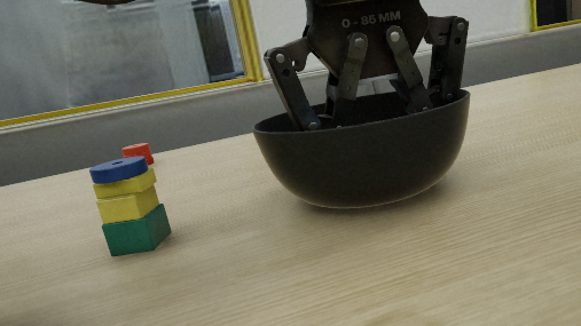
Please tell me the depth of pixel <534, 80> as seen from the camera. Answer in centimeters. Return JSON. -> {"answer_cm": 84.2}
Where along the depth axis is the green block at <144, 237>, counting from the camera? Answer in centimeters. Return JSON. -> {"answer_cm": 34.1}
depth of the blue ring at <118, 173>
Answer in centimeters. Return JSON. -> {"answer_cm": 33.3}
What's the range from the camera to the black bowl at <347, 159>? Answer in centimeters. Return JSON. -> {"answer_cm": 29.9}
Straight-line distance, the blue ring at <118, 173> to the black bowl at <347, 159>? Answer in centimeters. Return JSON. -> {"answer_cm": 15.5}
